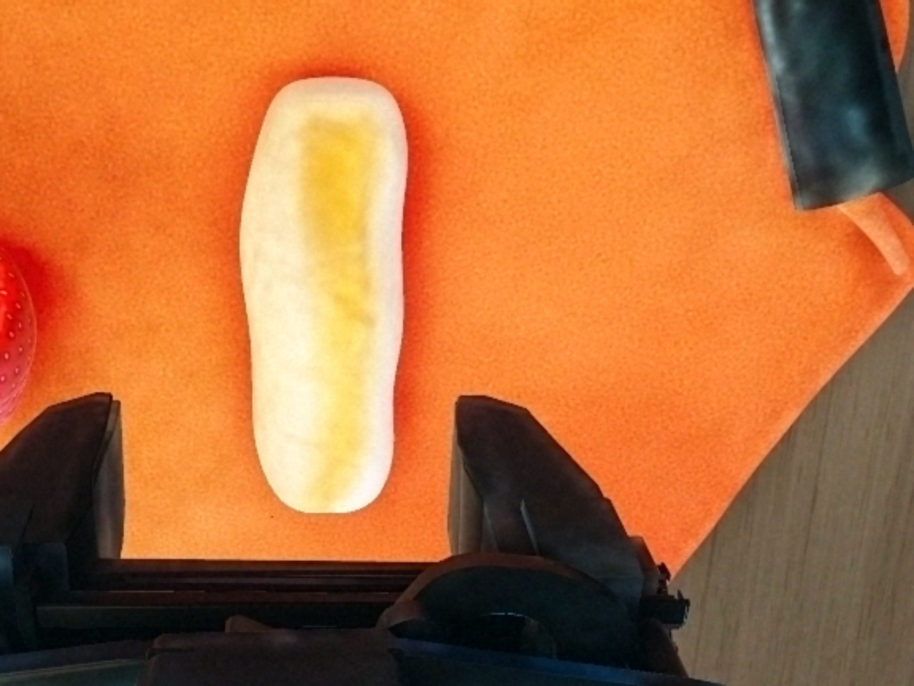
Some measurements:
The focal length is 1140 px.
Query: What forward advance puts the fingertips level with the point at 362,478? Use a full sentence.
Result: Only counting the approach direction, the point at 362,478 is forward of the fingertip plane by 0.052 m.
Query: How far forward along the tool axis does the elongated cream-colored food @ 303,219 sit relative to the gripper's fingertips? Use a full sentence.
Result: The forward offset of the elongated cream-colored food @ 303,219 from the gripper's fingertips along the gripper's axis is 0.050 m.
Query: What's the forward offset of the point at 851,586 from the fingertips along the tool axis? Use a full sentence.
Result: Looking down the gripper's axis, the fingertips are behind the point at 851,586 by 0.070 m.
Query: Lateral offset direction of the point at 362,478 relative to the TCP: left or right? Use a full sentence.
Result: Aligning the TCP with the point at 362,478 requires a shift to the right.
Query: For alignment with the point at 851,586, would you move the gripper left or right? Use a full sentence.
Result: To center on the point at 851,586, the arm must translate right.
